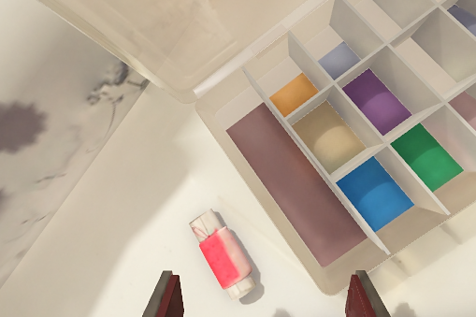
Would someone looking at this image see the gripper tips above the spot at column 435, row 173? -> No
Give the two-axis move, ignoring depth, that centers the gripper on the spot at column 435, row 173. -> 9.3 centimetres right and 2.9 centimetres up
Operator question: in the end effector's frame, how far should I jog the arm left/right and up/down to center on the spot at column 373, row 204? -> 6.1 centimetres right and 1.1 centimetres up
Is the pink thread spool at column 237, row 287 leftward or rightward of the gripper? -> Left
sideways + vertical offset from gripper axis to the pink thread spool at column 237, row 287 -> 1.4 centimetres left and 3.8 centimetres down
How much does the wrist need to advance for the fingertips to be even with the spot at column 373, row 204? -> Approx. 4.1 centimetres
